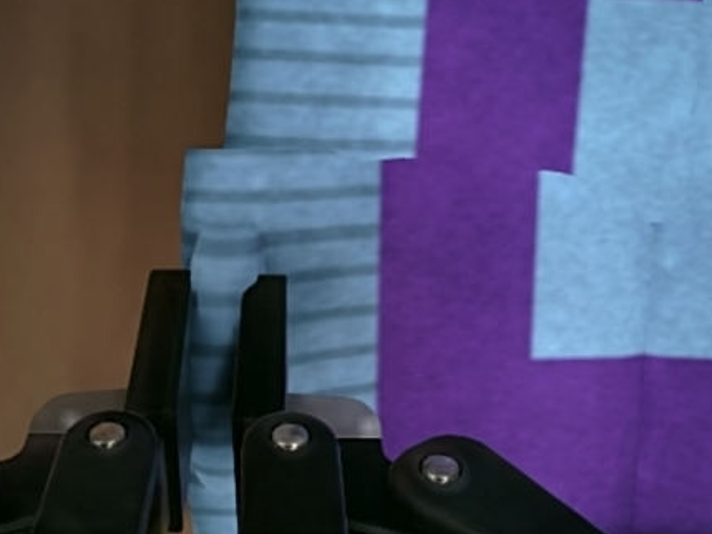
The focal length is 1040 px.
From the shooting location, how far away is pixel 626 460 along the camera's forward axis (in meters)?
0.199

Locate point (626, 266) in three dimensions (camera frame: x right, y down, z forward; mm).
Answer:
(49, 0, 191)

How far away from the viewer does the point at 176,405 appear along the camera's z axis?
133mm

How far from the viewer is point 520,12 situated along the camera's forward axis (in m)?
0.182

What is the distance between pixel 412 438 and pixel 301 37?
7.4 centimetres

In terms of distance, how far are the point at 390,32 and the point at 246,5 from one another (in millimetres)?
25

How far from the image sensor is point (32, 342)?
0.883 ft

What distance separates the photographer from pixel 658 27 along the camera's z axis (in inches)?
7.24

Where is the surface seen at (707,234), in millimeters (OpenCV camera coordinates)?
(63, -6, 192)

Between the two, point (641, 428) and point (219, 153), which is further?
point (641, 428)

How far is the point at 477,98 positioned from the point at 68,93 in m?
0.120

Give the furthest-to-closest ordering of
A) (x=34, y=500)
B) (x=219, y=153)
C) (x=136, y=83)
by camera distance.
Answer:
(x=136, y=83) > (x=219, y=153) > (x=34, y=500)

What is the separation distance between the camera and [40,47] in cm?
25.5

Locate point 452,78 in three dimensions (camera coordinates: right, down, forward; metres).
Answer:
(0.017, -0.033, 0.182)

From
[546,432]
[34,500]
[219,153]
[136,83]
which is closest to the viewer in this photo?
[34,500]

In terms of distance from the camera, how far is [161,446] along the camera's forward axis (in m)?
0.131

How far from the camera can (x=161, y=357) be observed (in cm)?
14.1

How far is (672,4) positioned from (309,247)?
7.6 cm

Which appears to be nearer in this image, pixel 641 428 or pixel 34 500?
pixel 34 500

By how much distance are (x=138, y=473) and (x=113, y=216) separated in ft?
0.506

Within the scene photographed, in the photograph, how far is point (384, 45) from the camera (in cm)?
18.0

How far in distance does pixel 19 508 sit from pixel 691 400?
0.422 feet
